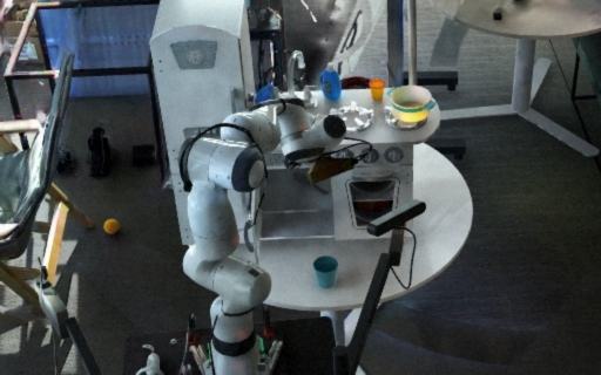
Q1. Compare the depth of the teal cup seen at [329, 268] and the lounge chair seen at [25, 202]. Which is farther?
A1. The lounge chair

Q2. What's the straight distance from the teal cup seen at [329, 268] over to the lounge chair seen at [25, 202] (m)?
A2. Roughly 1.27 metres

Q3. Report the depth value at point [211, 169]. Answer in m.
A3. Roughly 2.53 metres

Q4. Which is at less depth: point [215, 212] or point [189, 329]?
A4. Point [215, 212]

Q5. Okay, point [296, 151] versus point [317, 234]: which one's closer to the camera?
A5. Point [296, 151]

